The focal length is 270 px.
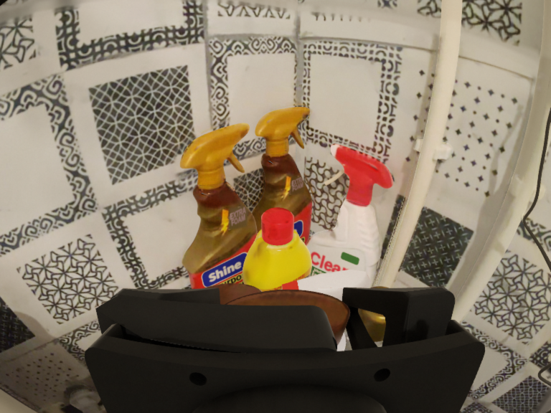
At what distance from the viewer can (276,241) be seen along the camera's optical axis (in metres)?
0.273

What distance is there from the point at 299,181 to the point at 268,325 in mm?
303

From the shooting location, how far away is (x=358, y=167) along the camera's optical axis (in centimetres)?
28.0

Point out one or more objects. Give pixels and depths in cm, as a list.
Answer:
- cream pipe [427,151]: 22.3 cm

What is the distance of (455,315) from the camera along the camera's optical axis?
0.827ft

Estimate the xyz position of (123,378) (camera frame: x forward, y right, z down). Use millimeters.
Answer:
(50, -37, 41)

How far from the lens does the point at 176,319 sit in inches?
2.73

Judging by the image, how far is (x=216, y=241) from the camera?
0.297m

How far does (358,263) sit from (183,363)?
29.7cm

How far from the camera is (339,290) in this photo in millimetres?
251

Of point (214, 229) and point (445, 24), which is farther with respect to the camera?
point (214, 229)

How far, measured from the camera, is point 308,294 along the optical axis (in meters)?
0.143

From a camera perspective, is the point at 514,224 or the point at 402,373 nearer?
the point at 402,373

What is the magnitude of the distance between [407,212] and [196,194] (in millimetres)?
219

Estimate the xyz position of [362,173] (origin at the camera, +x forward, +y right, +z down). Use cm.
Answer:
(28.0, 9.3, -3.5)

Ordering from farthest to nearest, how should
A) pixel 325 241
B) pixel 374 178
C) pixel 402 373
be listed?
pixel 325 241 → pixel 374 178 → pixel 402 373

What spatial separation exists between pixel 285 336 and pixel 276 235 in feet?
0.680

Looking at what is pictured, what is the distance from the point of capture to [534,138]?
141 mm
